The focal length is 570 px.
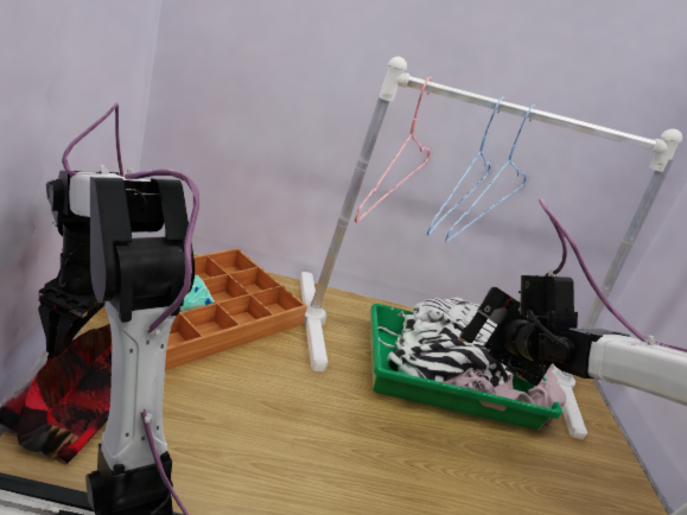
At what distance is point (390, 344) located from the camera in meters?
1.253

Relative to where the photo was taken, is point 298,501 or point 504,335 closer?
point 298,501

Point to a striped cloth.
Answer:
[441,306]

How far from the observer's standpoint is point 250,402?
3.235 ft

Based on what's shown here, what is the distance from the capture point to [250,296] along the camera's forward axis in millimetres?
1194

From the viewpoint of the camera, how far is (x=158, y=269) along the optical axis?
55.9cm

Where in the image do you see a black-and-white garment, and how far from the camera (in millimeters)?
(414, 326), 1239 millimeters

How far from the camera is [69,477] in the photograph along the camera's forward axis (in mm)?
767

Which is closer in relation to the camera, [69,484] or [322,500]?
[69,484]

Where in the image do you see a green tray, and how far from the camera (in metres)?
(433, 390), 1.088 metres

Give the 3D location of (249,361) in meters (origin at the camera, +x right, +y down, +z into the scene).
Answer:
(-0.180, 0.199, 1.081)

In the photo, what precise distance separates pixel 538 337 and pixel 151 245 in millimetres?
549

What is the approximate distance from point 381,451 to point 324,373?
201mm

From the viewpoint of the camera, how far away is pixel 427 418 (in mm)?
1078

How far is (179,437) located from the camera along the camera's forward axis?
87.9cm

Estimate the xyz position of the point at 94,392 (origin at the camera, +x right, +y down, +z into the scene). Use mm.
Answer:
(-397, 214, 885)

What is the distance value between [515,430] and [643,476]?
0.246 meters

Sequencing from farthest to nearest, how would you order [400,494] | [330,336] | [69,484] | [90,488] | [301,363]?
1. [330,336]
2. [301,363]
3. [400,494]
4. [69,484]
5. [90,488]

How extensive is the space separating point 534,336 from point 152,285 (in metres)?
0.537

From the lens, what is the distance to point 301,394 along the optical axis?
1040mm
